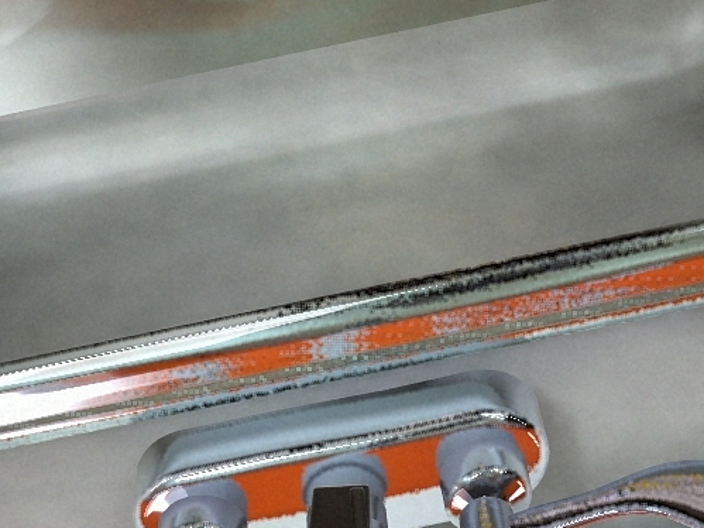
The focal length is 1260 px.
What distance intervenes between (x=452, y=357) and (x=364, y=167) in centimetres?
9.2

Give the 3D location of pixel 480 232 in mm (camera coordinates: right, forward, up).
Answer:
(46, 455, 11)

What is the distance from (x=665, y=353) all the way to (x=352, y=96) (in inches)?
6.34

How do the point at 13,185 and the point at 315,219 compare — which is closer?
the point at 315,219

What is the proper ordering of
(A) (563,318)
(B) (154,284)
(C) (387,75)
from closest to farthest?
(A) (563,318), (B) (154,284), (C) (387,75)

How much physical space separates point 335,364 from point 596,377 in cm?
9.7

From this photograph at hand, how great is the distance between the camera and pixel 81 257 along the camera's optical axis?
19.55 inches

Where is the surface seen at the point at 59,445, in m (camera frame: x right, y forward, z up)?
(-0.106, 0.467, -0.066)

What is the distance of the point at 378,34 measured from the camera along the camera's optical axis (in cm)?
50.2

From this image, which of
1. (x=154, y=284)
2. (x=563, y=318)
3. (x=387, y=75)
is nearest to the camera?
(x=563, y=318)

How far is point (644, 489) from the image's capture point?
0.407 metres

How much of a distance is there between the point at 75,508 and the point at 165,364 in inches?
3.16

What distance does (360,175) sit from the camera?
0.499 metres

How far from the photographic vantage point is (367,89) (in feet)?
1.671

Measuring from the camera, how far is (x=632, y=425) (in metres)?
0.478

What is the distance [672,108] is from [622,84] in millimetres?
22

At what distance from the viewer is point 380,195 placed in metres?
0.487

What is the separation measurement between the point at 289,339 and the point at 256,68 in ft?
0.409

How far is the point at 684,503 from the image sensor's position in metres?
0.396

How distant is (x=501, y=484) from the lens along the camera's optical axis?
431 millimetres

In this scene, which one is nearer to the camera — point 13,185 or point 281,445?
point 281,445

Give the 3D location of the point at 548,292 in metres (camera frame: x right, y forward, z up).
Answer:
(0.068, 0.437, -0.010)
